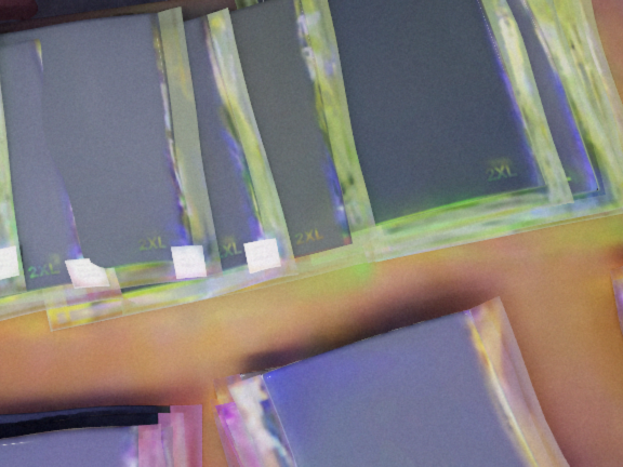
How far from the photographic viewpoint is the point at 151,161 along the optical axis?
1.026 meters

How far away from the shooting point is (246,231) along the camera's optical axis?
100.6 cm

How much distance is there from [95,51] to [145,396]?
1.410ft

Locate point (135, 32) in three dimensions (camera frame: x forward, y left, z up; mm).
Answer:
(1062, 219, 250)

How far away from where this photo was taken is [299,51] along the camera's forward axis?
3.413 ft

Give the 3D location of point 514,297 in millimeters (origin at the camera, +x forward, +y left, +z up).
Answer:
(1020, -244, -77)

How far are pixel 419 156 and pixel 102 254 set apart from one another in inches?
15.54

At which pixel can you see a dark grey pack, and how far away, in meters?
[296, 67], 1.037 meters

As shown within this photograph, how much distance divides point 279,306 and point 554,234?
0.346 metres

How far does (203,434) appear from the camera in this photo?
3.290ft

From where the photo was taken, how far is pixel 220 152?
102.9 centimetres

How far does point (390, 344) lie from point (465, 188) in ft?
0.709

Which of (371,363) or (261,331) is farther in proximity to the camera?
(261,331)

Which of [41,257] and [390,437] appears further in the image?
[41,257]

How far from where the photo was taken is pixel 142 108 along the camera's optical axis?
1.040 metres

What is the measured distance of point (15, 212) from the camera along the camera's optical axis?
1.034 meters

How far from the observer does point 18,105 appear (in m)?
1.060

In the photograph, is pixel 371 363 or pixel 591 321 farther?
pixel 591 321
